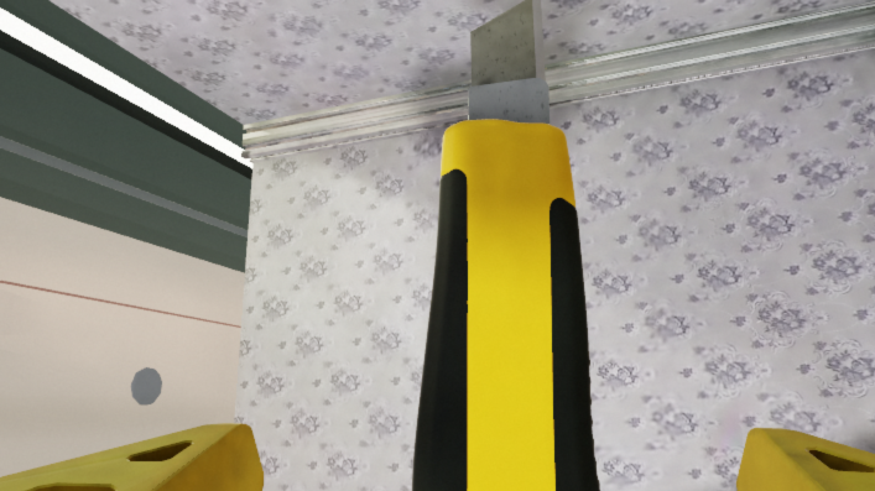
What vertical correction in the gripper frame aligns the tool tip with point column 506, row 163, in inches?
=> Up by 0.9 inches.
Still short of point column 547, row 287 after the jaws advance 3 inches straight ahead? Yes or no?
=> No.
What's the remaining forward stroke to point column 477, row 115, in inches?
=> About 3.1 inches.
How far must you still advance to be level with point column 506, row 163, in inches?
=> About 2.6 inches.
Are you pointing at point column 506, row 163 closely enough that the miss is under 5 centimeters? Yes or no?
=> Yes.
